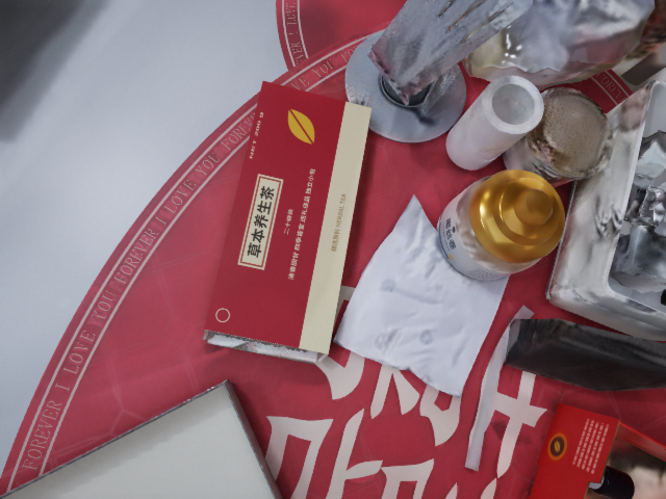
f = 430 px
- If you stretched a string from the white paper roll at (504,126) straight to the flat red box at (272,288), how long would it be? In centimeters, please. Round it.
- The distance is about 28 centimeters.
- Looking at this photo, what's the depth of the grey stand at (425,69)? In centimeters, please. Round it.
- Estimated at 40 centimeters.
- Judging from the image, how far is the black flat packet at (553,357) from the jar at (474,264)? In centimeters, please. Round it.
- Straight line: 12 centimeters.
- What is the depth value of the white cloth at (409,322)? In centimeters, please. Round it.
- The white cloth at (409,322) sits about 47 centimeters away.
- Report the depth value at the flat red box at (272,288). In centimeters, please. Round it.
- I'd say 44 centimeters.
